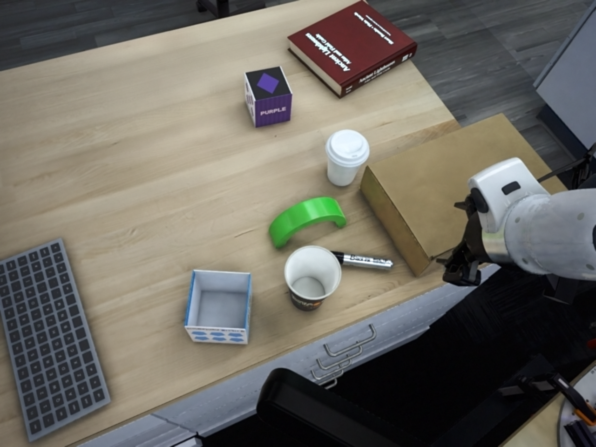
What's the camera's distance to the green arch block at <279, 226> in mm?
It's 799 mm away.

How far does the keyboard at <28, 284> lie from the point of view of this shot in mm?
The camera is 738 mm from the keyboard at <28, 284>.

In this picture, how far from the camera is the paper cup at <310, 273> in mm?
I'd estimate 781 mm.

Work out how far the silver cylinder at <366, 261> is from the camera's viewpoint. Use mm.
Looks like 800 mm.

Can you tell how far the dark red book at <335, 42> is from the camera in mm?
1042 mm from the camera.

